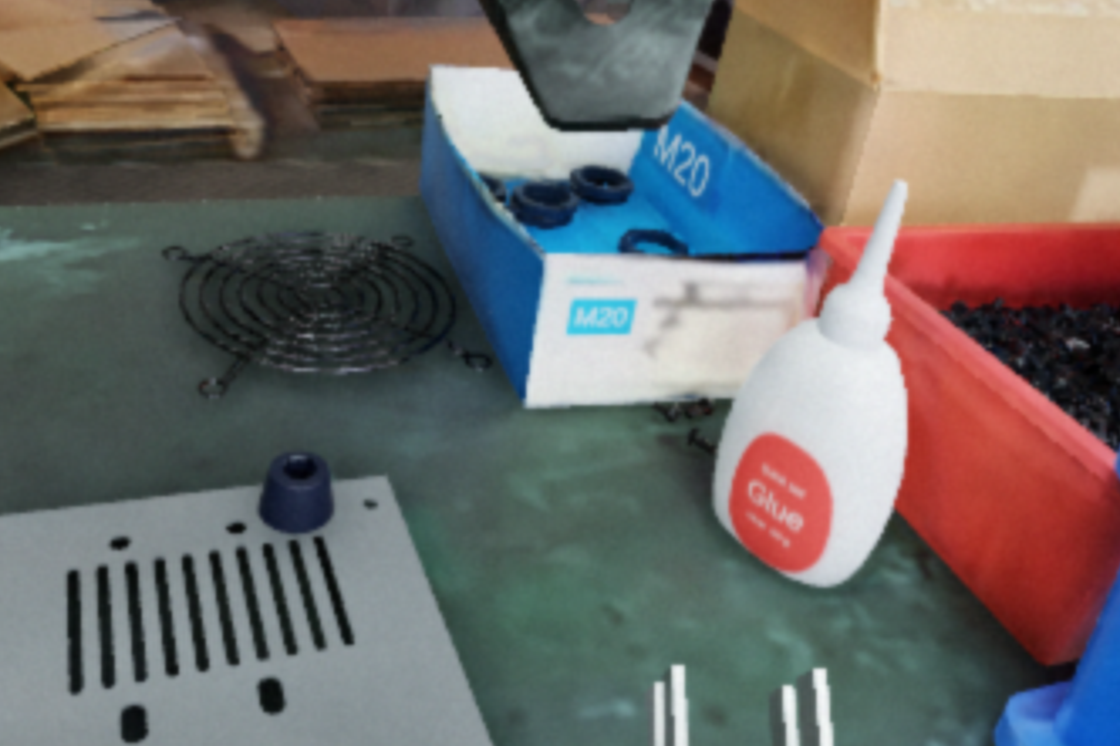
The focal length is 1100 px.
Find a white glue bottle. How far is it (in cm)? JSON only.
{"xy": [818, 514], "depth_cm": 26.9}
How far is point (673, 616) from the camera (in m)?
0.27
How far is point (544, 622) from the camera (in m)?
0.26
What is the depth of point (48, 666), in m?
0.22
